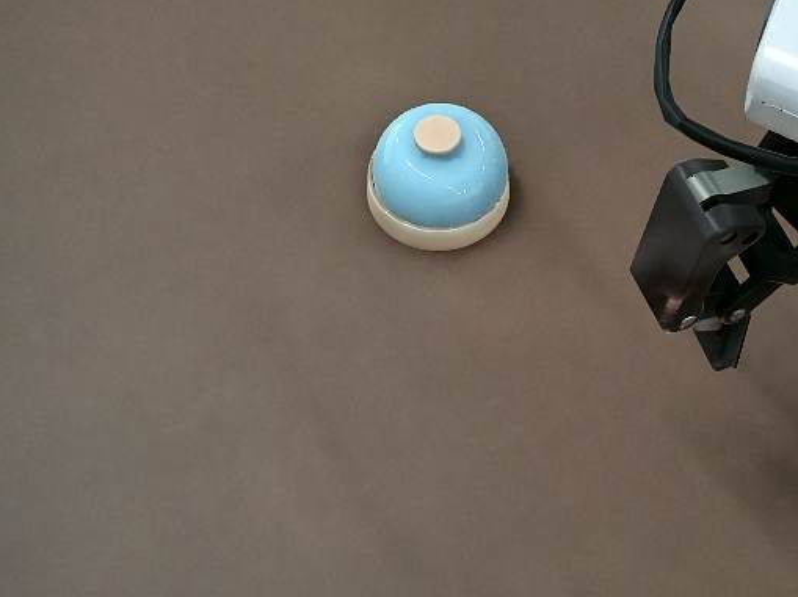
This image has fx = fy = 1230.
How far does the blue bell lie from the point of view of this shot?
Answer: 526 mm
Do you know how wide the blue bell is?
Answer: 63 mm
